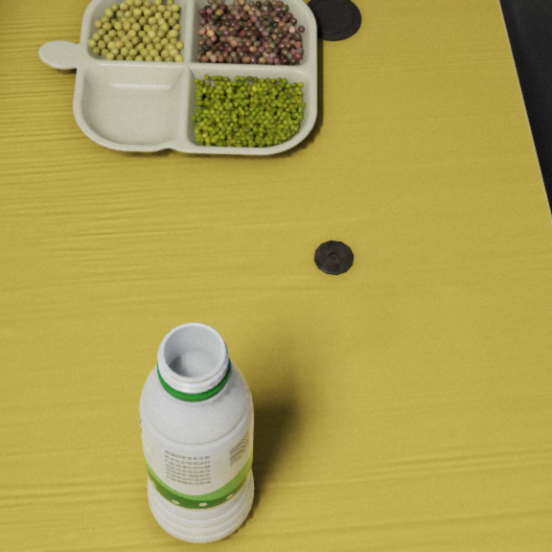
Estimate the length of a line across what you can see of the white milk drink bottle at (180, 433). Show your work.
True size ≈ 5.9 cm
Edges: (140, 433), (253, 433)
Size in the image = 253 − 140 = 113 px
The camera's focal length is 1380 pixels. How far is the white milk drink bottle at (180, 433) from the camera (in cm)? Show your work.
Depth = focal length × true size / size in the image = 1380 × 5.9 / 113 = 72.1 cm
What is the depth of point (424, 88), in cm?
102.0
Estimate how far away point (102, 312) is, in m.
0.905
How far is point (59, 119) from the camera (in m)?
0.984
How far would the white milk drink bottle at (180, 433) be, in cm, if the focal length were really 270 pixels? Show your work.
Depth = focal length × true size / size in the image = 270 × 5.9 / 113 = 14.1 cm
